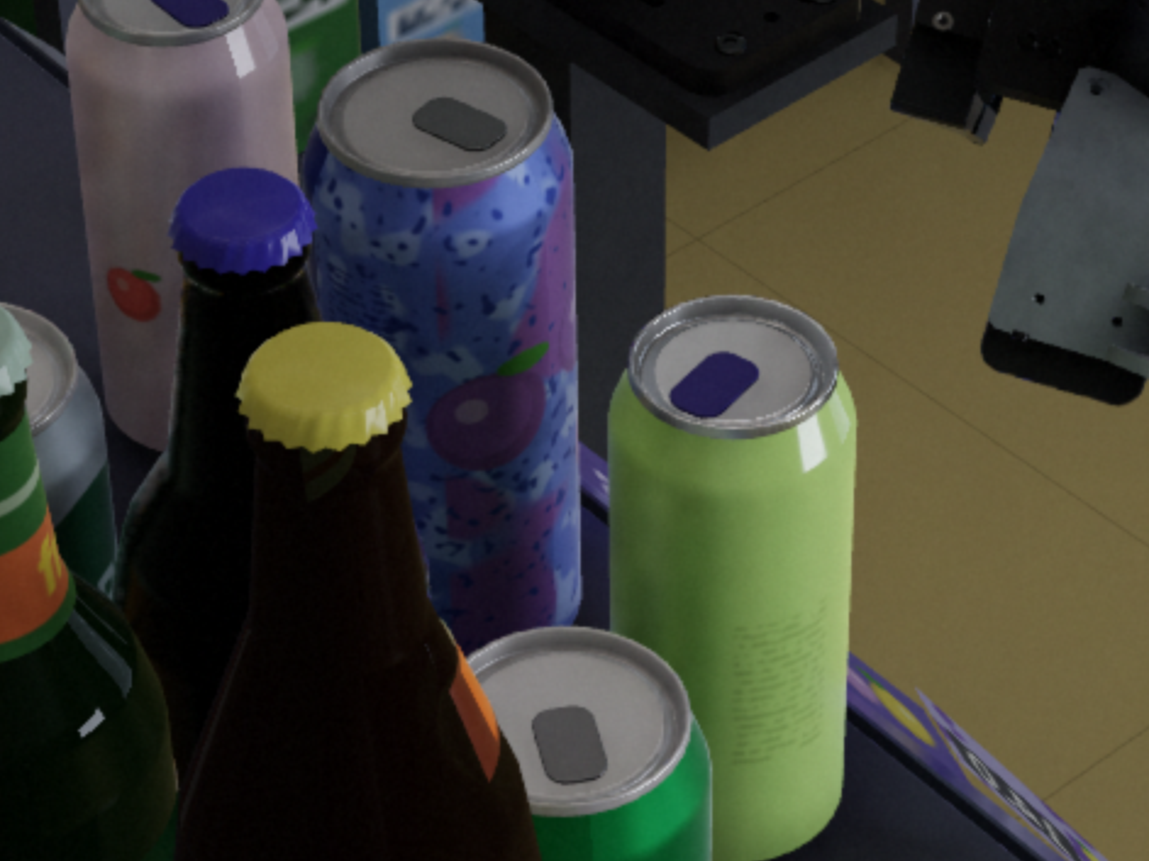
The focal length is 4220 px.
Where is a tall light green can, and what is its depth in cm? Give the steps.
Pixel: (755, 615)
Endpoints: (610, 580), (850, 580)
Size in the image = 850 - 610 = 240 px
True size: about 5.7 cm
Distance = focal length * true size / size in the image = 4220 * 5.7 / 240 = 100.2 cm
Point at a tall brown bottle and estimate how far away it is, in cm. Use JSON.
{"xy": [335, 657], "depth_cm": 77.8}
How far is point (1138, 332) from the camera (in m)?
1.043
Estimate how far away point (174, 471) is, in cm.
92.5
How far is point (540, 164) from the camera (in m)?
1.005
